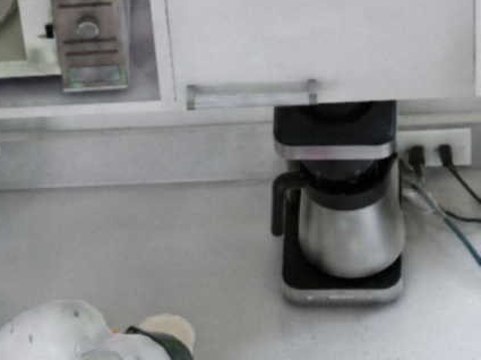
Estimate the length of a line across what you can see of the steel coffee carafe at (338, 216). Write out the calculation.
Real size ≈ 19.0 cm
Edge pixels: (270, 223), (401, 211)
Size in pixels = √((401 − 270)² + (223 − 211)²) = 132 px
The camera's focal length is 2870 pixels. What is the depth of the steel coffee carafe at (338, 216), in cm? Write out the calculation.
Distance = focal length × real size ÷ size in pixels = 2870 × 19.0 ÷ 132 = 413.1 cm
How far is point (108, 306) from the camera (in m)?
4.243
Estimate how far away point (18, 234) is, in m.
4.364
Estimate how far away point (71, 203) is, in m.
4.401
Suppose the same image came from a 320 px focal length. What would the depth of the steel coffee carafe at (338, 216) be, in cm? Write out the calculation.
Distance = focal length × real size ÷ size in pixels = 320 × 19.0 ÷ 132 = 46.1 cm
